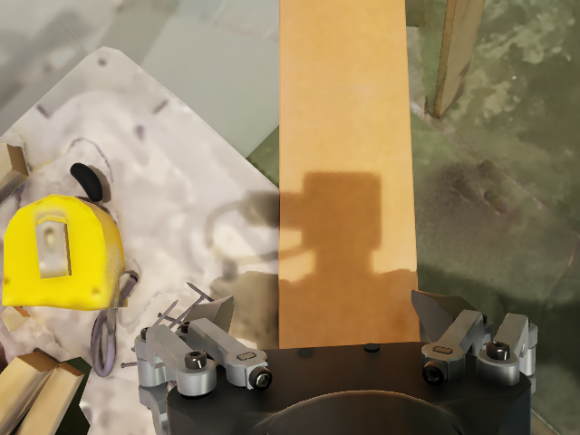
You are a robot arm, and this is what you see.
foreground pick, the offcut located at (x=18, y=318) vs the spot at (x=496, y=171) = the offcut located at (x=18, y=318)
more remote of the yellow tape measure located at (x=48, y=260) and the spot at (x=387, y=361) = the yellow tape measure located at (x=48, y=260)
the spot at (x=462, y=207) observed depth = 95.5 cm
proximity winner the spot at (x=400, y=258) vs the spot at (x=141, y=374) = the spot at (x=141, y=374)
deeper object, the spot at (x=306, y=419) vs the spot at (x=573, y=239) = the spot at (x=573, y=239)
